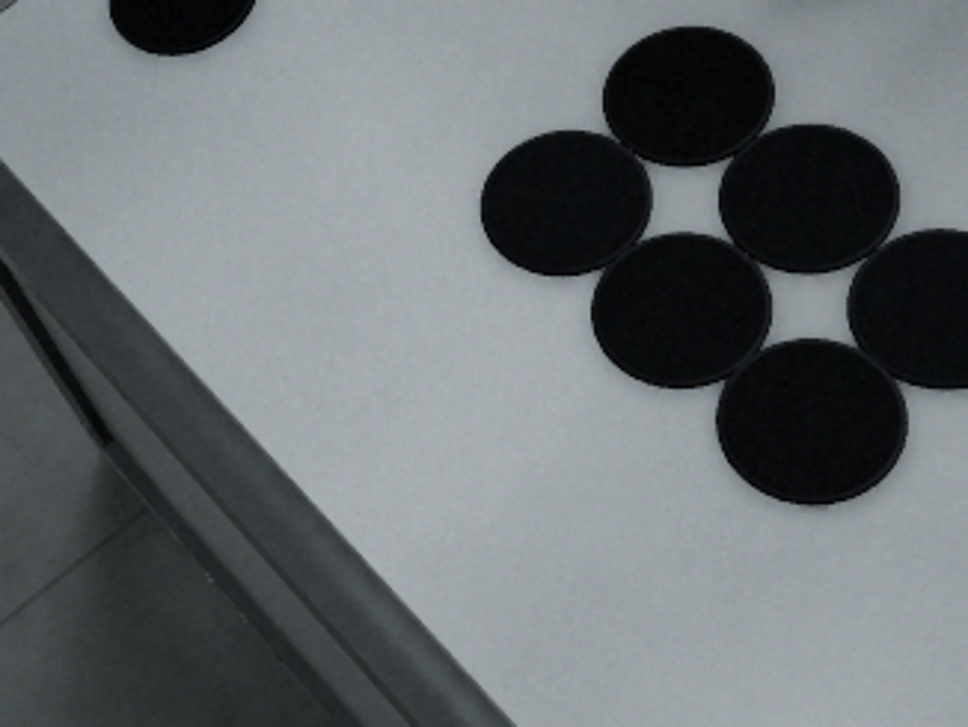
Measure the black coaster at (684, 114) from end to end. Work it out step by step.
Physical size ≈ 11.2 cm
Edge pixels: (603, 97), (774, 97)
Size in the image = 774 − 603 = 171 px
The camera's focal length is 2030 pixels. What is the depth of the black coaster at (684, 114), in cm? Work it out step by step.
Depth = focal length × physical size ÷ size in the image = 2030 × 11.2 ÷ 171 = 133.0 cm
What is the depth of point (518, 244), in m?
1.336
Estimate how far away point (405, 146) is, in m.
1.394
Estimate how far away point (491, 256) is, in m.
1.342
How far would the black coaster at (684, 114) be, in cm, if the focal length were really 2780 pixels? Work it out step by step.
Depth = focal length × physical size ÷ size in the image = 2780 × 11.2 ÷ 171 = 182.1 cm
